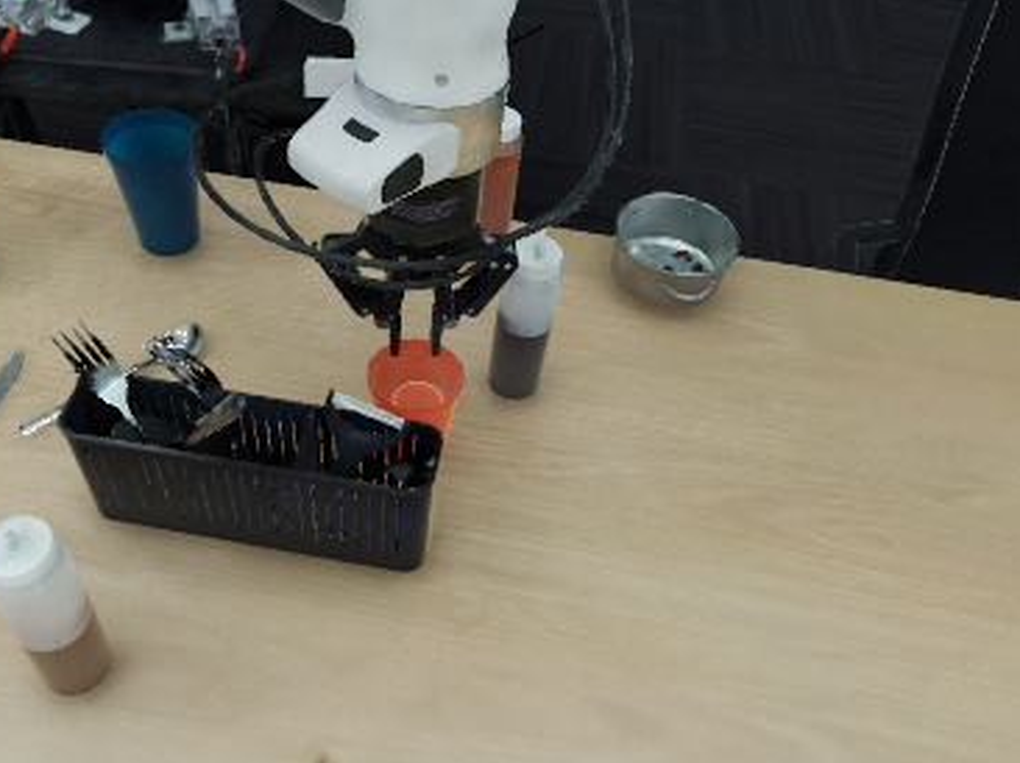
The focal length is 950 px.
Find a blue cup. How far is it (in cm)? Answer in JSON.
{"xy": [149, 193], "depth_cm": 84.8}
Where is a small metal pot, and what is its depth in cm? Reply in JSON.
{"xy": [673, 226], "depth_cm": 97.2}
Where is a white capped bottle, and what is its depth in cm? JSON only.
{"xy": [85, 653], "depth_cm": 60.0}
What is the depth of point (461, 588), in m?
0.71
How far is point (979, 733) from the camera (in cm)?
66.1
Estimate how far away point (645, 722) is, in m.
0.65
